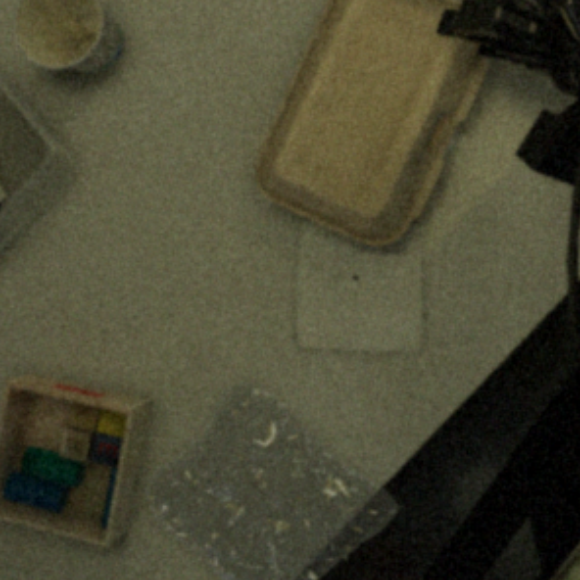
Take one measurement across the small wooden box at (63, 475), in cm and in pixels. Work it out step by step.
Real span ≈ 14.3 cm
Edges: (52, 532), (81, 384)
Apparent span = √((81 - 52)² + (532 - 384)²) = 151 px
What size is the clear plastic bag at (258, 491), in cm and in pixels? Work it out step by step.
Real span ≈ 17.8 cm
Edges: (200, 433), (333, 566)
Apparent span = √((333 - 200)² + (566 - 433)²) = 188 px
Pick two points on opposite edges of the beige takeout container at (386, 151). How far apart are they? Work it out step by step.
Real span ≈ 16.0 cm
Edges: (296, 70), (450, 140)
Apparent span = √((450 - 296)² + (140 - 70)²) = 169 px
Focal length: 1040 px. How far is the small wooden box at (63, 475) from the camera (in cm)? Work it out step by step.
Depth = focal length × real span / apparent span = 1040 × 14.3 / 151 = 98.5 cm
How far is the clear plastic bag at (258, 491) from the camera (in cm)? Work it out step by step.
Depth = focal length × real span / apparent span = 1040 × 17.8 / 188 = 98.5 cm
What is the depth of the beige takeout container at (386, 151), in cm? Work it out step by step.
Depth = focal length × real span / apparent span = 1040 × 16.0 / 169 = 98.5 cm
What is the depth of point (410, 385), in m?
1.006
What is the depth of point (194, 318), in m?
1.051
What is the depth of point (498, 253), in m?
0.996
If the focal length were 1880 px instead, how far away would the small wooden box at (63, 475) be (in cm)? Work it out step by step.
Depth = focal length × real span / apparent span = 1880 × 14.3 / 151 = 178.0 cm
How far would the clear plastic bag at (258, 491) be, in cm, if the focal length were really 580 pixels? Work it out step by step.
Depth = focal length × real span / apparent span = 580 × 17.8 / 188 = 54.9 cm
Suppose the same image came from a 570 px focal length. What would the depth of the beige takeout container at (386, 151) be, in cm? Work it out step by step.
Depth = focal length × real span / apparent span = 570 × 16.0 / 169 = 54.0 cm
